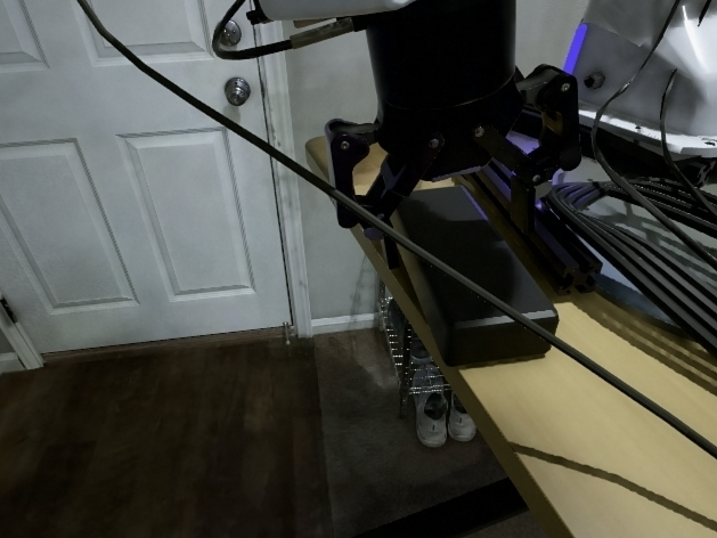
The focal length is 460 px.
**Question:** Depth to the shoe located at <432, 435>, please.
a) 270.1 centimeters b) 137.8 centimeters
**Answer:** b

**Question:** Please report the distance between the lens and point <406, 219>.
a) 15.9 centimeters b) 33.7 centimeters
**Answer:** b

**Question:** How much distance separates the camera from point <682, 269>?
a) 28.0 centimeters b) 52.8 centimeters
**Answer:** a

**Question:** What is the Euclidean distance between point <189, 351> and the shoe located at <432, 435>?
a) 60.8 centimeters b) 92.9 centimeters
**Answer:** b

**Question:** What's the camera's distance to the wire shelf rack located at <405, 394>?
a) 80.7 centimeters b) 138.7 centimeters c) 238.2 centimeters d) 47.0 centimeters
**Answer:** b

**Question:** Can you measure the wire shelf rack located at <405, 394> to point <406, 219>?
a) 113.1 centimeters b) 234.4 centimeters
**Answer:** a

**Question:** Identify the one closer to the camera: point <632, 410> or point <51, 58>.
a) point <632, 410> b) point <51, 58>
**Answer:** a

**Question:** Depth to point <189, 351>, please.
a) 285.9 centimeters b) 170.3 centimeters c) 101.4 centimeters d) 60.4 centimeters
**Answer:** b

